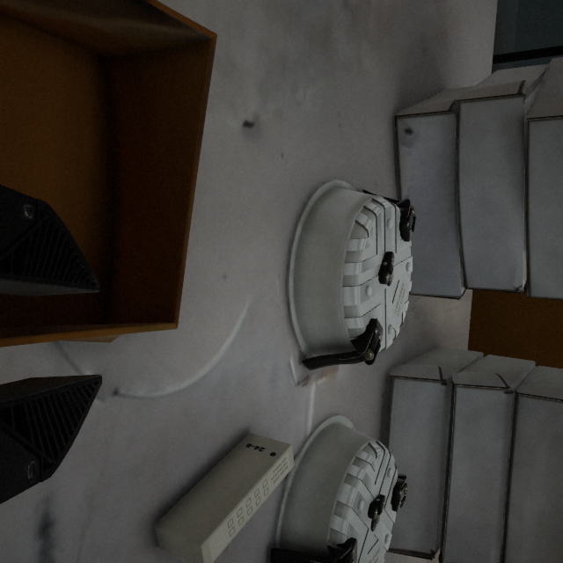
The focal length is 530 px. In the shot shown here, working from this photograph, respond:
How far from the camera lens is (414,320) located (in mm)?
674

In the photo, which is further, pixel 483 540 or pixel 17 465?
pixel 483 540

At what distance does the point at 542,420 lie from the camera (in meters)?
0.557

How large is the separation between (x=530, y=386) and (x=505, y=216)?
0.193 metres

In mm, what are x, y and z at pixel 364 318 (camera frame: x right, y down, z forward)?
(63, 29, 407)

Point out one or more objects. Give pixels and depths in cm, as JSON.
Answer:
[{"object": "closed box", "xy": [486, 181], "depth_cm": 53.6}, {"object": "white round light", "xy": [363, 229], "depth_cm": 40.2}]

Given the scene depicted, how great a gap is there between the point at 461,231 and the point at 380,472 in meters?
0.265

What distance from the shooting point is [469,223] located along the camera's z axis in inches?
22.09

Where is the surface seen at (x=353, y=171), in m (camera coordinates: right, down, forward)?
(0.066, -0.101, 0.489)

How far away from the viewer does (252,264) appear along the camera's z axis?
364mm

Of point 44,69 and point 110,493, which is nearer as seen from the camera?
point 44,69

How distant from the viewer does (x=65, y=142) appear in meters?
0.233

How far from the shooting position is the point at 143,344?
0.936 feet

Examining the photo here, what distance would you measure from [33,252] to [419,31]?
0.581m

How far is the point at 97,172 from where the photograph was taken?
248mm

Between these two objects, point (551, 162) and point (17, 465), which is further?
point (551, 162)

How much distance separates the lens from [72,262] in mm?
175

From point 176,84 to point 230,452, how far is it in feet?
0.784
